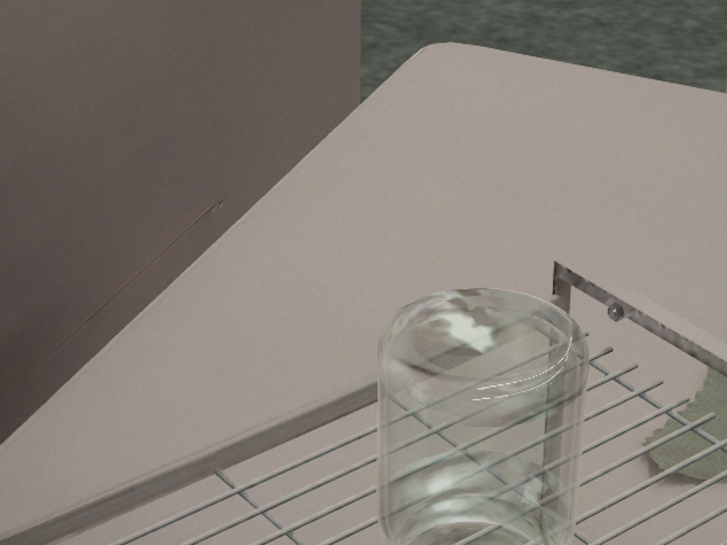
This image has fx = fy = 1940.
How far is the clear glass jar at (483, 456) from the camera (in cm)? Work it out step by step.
Physical span ≈ 7.6 cm
Edges: (377, 455), (580, 457)
Span in pixels = √((580 - 377)² + (457 - 455)²) = 203 px
Depth = focal length · physical span / span in pixels = 1940 · 7.6 / 203 = 72.6 cm
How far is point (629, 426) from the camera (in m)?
0.861
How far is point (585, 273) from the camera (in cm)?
92.5
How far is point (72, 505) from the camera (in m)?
0.787
